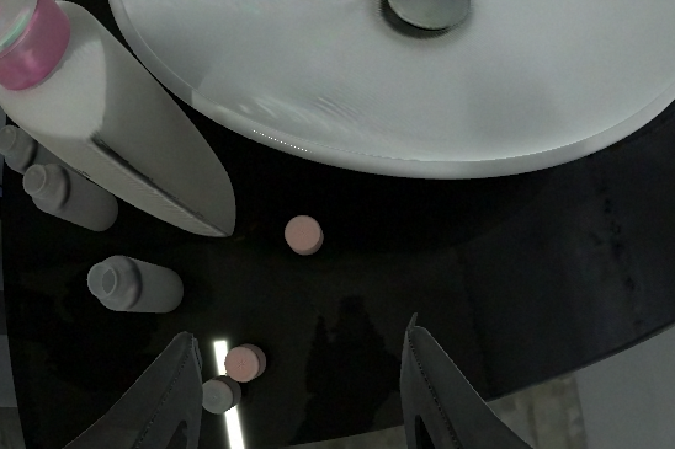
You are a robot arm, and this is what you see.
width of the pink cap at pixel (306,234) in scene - 2.3 centimeters.
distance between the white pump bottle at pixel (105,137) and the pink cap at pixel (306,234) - 16.6 centimeters.
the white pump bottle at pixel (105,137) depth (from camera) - 15.1 centimeters.
